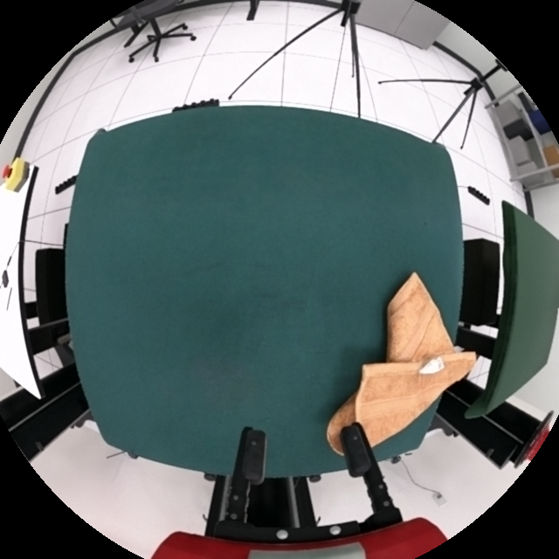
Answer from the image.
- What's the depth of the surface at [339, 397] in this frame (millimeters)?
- about 299 mm
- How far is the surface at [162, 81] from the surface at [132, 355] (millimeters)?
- about 1763 mm
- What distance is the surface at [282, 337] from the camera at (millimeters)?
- about 288 mm
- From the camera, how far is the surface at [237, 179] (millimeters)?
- about 273 mm
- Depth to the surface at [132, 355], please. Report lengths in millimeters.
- about 276 mm
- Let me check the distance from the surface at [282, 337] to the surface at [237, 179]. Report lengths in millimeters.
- about 229 mm
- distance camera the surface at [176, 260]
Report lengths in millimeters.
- about 274 mm
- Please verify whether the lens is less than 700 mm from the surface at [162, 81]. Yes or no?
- no
